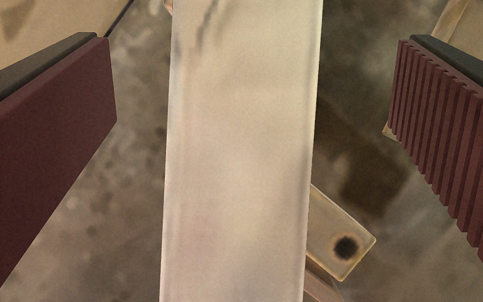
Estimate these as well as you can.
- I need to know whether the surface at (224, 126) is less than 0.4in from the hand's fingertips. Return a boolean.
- false
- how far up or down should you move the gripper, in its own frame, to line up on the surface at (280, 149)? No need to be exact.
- down: 1in
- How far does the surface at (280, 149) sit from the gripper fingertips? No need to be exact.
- around 1in
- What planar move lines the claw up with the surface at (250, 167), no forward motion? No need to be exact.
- left: 0in, down: 1in
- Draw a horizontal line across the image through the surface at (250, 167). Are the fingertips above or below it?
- above
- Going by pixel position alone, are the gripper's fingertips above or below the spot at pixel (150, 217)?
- above
